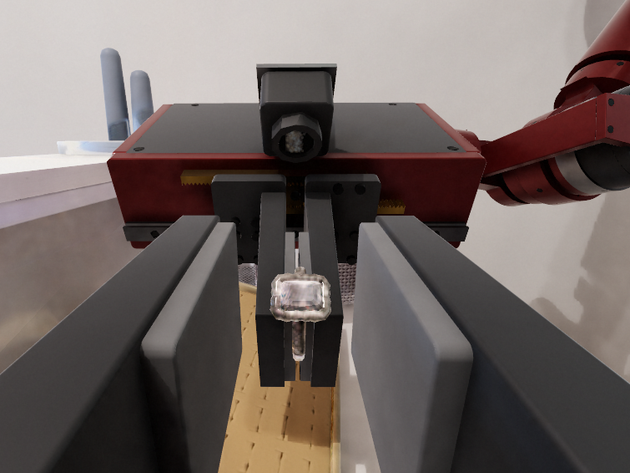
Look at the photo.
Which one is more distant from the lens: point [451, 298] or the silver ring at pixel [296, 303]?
It would be the silver ring at pixel [296, 303].
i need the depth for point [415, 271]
Its depth is about 0.045 meters.
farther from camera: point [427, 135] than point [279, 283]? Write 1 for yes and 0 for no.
1
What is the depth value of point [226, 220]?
It's roughly 0.141 meters from the lens.
